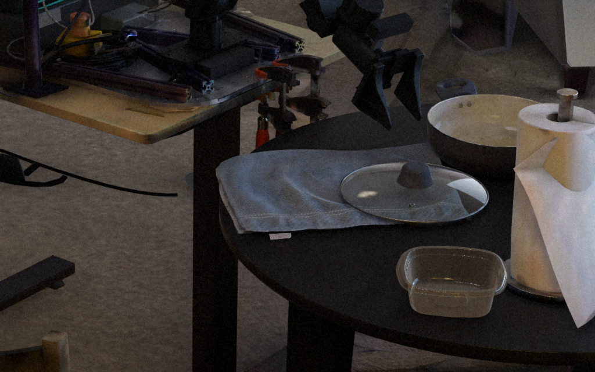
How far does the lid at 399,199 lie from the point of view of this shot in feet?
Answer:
11.6 feet
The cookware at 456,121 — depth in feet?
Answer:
12.8 feet
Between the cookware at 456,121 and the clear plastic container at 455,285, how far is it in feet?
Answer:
2.2 feet
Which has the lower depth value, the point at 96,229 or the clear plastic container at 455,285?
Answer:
the clear plastic container at 455,285
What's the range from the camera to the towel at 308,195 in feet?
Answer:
11.8 feet
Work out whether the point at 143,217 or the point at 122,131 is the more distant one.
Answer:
the point at 143,217
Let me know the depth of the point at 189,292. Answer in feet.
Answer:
16.1 feet
